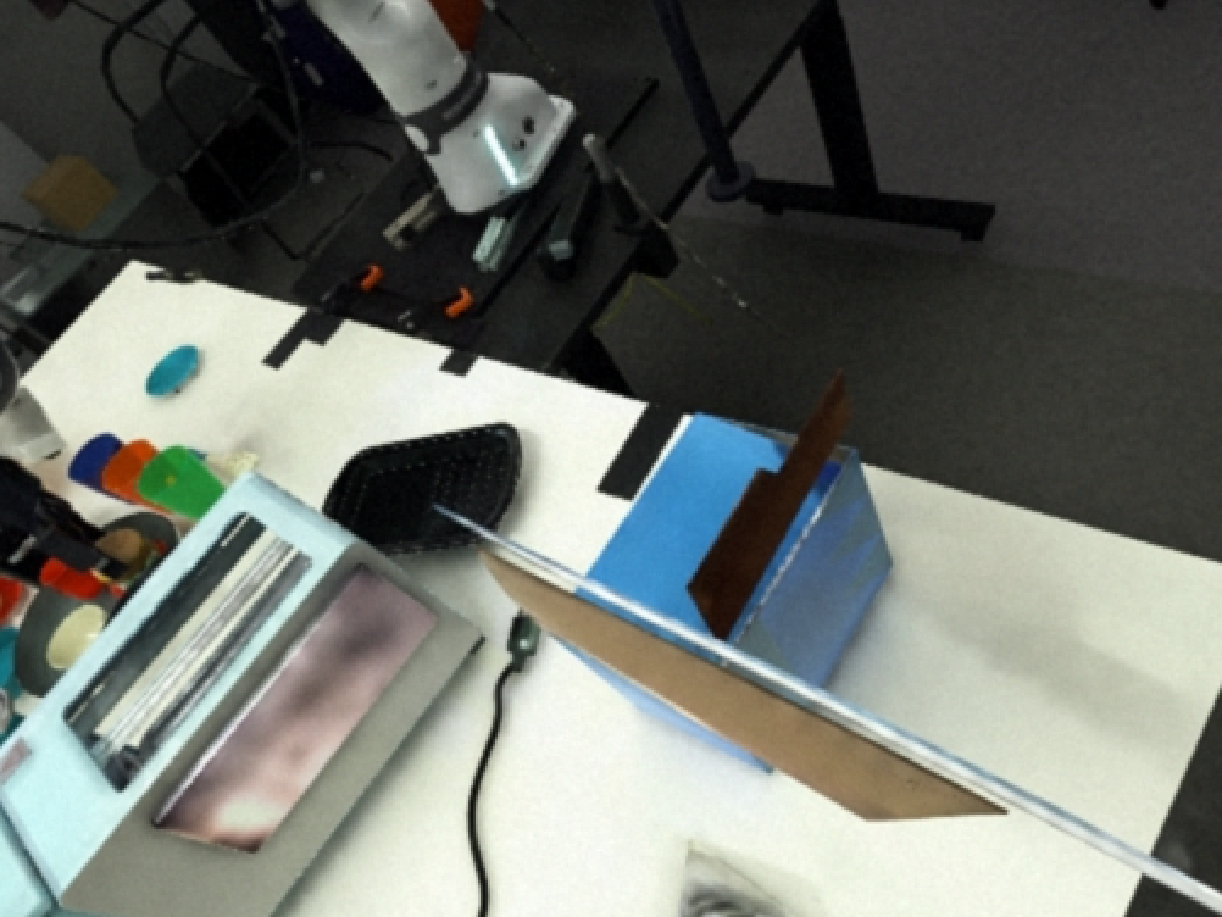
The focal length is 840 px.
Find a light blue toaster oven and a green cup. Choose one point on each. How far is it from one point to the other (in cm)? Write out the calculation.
Light blue toaster oven: pixel (50, 903), depth ≈ 57.2 cm
Green cup: pixel (186, 486), depth ≈ 101.0 cm
Gap in the image plane ≈ 37.1 cm
Depth gap = 101.0 - 57.2 = 43.8 cm
Straight-line distance = √(gap in the image plane² + depth gap²) = √(37.1² + 43.8²) = 57.4 cm
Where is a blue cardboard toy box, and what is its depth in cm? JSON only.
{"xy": [742, 525], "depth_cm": 48.1}
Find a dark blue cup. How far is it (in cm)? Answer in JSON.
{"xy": [91, 457], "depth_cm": 113.0}
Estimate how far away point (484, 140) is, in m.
1.091
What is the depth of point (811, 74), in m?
1.713
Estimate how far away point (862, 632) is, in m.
0.670
